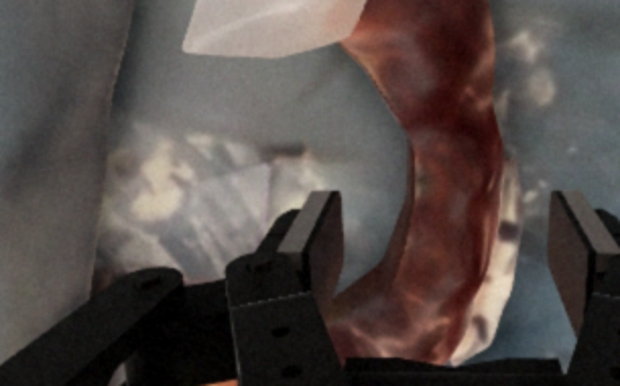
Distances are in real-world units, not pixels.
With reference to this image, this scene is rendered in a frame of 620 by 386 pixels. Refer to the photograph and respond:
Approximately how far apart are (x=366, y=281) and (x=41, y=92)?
0.383ft

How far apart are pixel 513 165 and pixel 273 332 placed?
0.134 m

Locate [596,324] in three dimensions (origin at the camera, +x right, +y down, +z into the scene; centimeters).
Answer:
(4.0, 1.8, 7.9)

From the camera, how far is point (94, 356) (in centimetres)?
9.6

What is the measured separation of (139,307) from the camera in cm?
10.7

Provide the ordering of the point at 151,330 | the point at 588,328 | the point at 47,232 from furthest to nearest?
the point at 47,232, the point at 151,330, the point at 588,328

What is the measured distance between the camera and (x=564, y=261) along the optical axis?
5.17 inches

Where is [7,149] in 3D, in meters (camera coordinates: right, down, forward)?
(-0.076, -0.012, 0.173)

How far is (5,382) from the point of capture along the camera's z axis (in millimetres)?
92

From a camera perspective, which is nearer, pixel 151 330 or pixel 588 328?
pixel 588 328

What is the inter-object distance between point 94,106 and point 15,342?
7.6cm

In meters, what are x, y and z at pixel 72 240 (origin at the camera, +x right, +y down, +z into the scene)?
(-0.075, 0.015, 0.219)

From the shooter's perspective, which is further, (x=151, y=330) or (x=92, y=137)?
(x=92, y=137)

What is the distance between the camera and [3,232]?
0.192 m

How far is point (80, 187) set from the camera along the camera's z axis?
0.215 meters

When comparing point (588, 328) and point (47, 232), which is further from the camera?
point (47, 232)

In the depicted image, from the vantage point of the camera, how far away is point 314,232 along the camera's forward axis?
130 mm

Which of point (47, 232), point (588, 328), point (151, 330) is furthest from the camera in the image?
point (47, 232)

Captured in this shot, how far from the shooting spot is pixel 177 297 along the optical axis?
11.3 centimetres

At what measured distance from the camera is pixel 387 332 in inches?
8.02

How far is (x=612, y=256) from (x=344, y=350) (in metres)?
0.124

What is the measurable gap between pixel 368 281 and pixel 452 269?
0.124 ft

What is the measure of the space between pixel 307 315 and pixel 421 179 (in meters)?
0.112
